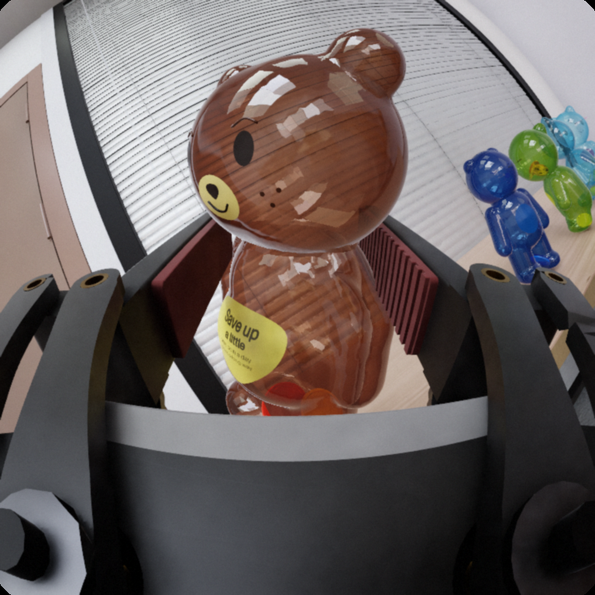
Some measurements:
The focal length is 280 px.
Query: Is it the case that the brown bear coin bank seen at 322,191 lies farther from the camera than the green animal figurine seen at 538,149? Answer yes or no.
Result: no
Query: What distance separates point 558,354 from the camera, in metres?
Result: 0.157
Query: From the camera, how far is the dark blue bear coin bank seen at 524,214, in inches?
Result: 9.2
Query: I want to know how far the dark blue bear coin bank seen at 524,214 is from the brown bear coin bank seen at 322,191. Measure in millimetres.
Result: 303
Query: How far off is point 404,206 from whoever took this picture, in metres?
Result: 0.594
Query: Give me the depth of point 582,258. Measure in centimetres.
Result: 20.6
